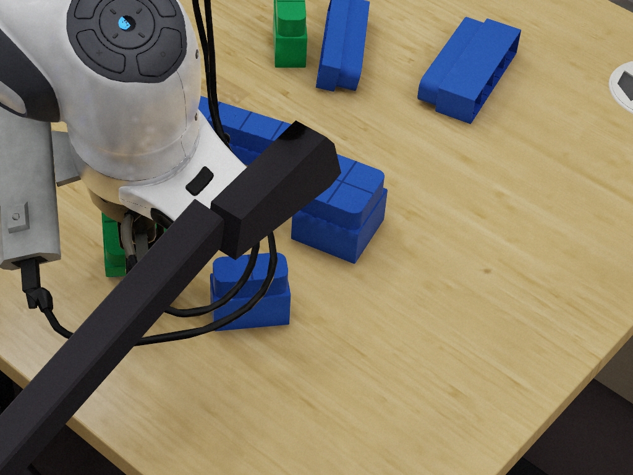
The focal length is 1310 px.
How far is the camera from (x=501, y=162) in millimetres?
1233

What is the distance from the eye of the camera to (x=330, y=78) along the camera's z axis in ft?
4.191

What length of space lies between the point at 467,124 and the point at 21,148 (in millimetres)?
506

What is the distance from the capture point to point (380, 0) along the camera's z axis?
1.396 meters

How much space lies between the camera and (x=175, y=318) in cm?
108.5

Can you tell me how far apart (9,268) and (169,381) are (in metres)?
0.194

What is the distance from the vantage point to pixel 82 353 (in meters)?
0.620

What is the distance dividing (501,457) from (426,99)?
1.333ft

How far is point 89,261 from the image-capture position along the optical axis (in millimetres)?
1123

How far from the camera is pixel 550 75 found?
1.325m

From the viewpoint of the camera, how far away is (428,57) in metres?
1.335

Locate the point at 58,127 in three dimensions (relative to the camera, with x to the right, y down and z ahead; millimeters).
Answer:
(-244, -104, 1236)

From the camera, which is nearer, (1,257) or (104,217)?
(1,257)

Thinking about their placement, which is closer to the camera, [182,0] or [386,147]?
[386,147]

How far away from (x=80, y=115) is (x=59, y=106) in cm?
2.5

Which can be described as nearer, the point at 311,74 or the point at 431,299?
the point at 431,299

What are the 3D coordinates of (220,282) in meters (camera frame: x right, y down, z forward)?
(-0.076, 0.036, 1.037)
